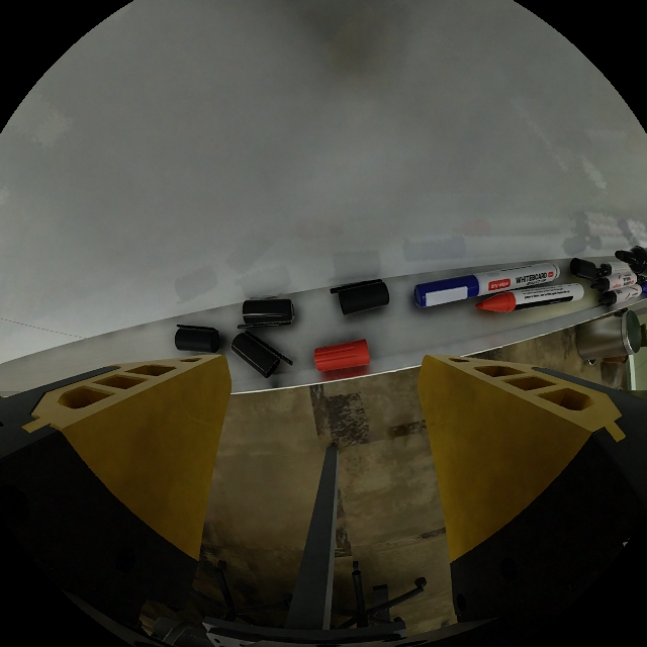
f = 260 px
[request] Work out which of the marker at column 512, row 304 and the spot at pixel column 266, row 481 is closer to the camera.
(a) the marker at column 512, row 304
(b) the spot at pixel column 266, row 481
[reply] (a)
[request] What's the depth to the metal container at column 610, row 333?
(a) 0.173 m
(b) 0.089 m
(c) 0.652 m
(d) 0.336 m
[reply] (c)
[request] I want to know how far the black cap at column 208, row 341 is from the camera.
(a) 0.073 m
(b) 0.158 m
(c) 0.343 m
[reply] (b)
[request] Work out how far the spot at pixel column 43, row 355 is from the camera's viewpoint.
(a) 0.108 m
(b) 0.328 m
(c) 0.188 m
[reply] (c)
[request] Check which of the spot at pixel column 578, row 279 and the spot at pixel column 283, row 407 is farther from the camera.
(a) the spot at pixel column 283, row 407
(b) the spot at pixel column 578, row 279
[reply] (a)
